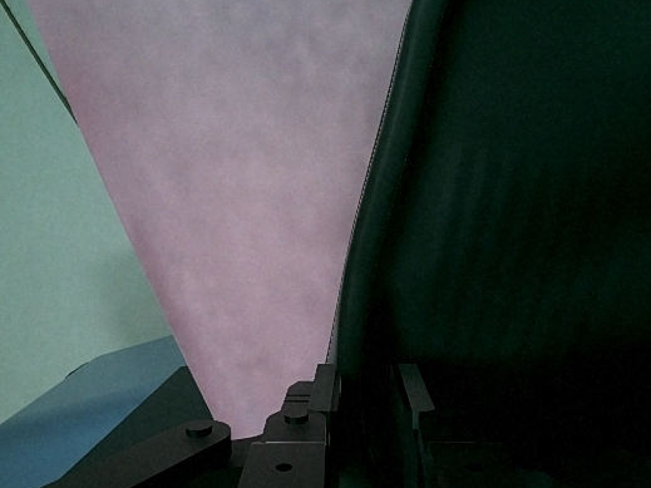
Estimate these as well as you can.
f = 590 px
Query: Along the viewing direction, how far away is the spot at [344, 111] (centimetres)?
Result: approximately 18.9 cm
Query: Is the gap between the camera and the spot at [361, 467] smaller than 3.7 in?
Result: no
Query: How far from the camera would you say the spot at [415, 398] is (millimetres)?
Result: approximately 132 mm
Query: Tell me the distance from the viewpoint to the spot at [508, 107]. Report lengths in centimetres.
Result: approximately 14.8 cm
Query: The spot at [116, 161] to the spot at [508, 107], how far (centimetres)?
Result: approximately 14.1 cm
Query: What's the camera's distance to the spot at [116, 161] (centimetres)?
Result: approximately 21.6 cm
